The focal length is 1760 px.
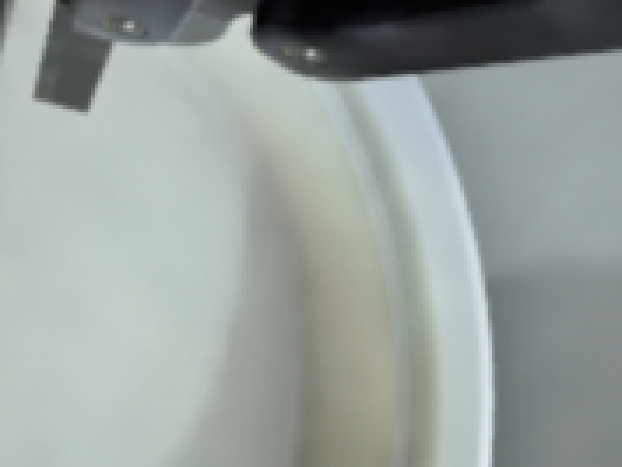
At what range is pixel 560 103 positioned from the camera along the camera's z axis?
32.5 centimetres

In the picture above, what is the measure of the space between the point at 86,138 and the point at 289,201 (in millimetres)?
37

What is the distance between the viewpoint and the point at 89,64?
0.672ft

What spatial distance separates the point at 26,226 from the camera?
0.295m

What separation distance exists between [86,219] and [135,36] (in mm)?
116

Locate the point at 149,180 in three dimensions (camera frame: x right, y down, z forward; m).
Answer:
(-0.028, -0.009, 0.302)

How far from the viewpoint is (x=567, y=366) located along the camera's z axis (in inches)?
12.38

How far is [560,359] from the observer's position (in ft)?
1.032

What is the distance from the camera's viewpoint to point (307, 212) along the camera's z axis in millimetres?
303

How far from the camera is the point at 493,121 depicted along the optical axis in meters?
0.321

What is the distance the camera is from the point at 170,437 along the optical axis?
0.962 ft

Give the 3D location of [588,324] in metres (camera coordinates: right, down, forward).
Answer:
(0.049, 0.016, 0.317)

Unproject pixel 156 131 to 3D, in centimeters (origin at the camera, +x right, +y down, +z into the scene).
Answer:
(-2.7, -1.8, 30.4)

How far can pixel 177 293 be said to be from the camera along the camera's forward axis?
0.980ft
